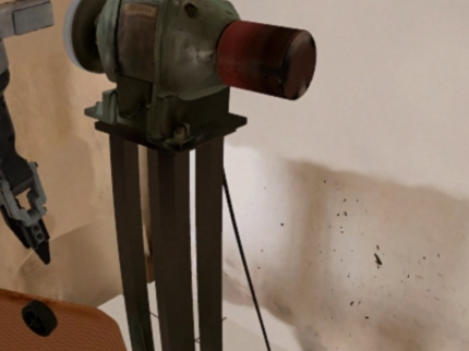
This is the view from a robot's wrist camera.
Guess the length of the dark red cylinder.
4.5 in

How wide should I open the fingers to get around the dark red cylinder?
3.0 in

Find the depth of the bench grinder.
22.4 in

